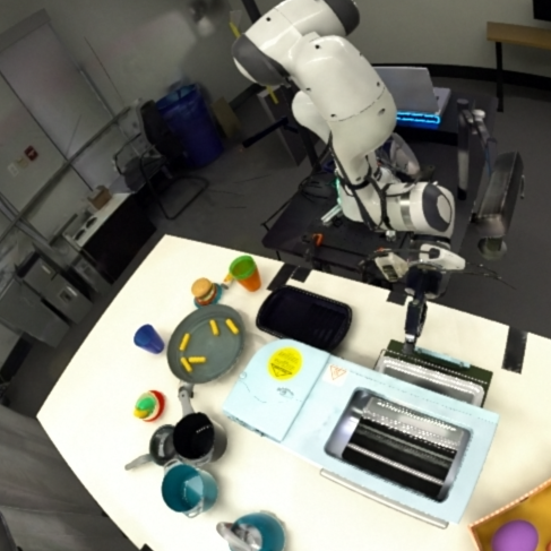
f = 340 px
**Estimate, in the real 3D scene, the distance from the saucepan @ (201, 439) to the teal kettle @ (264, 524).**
28.5 cm

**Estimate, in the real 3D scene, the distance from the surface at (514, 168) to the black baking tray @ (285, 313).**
67.8 cm

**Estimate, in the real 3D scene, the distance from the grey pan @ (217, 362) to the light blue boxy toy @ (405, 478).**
56.0 cm

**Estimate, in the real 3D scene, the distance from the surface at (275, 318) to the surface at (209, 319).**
20.8 cm

